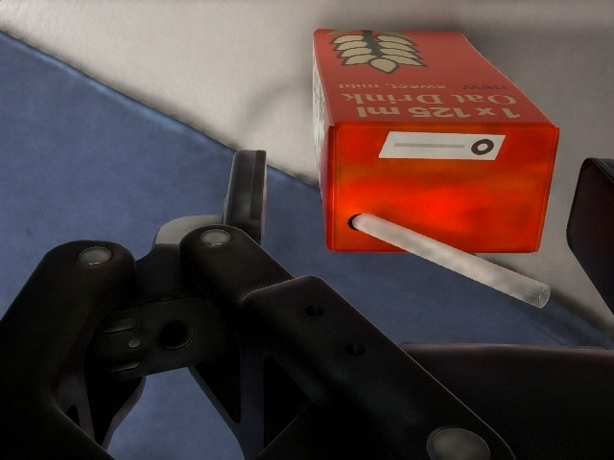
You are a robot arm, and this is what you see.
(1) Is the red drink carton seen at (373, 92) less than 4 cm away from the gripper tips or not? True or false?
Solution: True
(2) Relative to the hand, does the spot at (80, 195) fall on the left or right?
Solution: left
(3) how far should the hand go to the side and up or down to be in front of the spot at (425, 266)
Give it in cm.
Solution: 1.9 to the right, 6.9 down
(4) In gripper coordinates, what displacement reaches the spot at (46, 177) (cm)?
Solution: 11.2 to the left, 3.2 down, 7.2 forward
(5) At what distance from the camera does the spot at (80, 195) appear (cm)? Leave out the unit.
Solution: 25.1
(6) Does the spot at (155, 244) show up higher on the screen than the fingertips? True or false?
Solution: False
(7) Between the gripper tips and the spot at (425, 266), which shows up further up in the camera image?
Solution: The gripper tips
